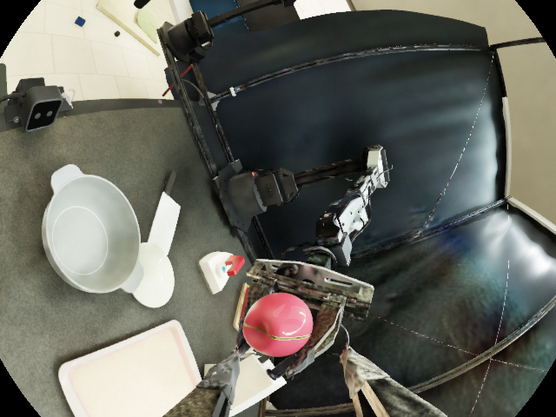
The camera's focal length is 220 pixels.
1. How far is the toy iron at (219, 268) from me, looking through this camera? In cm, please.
~42.9 centimeters
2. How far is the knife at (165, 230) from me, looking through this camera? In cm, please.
~34.7 centimeters
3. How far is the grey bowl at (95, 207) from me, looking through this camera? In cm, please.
~20.7 centimeters
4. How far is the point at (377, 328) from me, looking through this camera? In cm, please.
~53.6 centimeters
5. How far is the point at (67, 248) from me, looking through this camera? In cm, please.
~15.8 centimeters
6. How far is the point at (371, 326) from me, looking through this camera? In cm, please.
~55.4 centimeters
